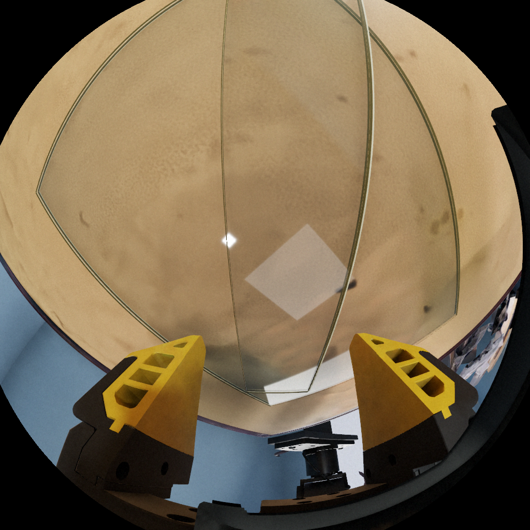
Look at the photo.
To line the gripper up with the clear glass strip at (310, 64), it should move 0.9 cm right and 12.0 cm up.
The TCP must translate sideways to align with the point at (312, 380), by 2.8 cm right.
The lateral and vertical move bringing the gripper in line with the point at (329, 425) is 12.7 cm right and 35.6 cm down.
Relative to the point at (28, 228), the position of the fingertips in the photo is lower.
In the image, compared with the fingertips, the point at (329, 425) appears lower.
